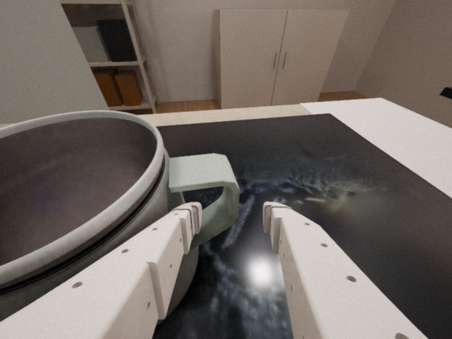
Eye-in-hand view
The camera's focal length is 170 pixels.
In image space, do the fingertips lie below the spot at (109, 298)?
no
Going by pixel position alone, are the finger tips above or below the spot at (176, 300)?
above
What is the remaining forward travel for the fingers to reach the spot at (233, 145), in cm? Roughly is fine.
17 centimeters
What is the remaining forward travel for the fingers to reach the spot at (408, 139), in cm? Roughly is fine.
19 centimeters
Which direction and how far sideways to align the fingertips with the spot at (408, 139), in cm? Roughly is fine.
right by 27 centimeters
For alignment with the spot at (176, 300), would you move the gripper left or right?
left
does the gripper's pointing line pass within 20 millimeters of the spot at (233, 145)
yes
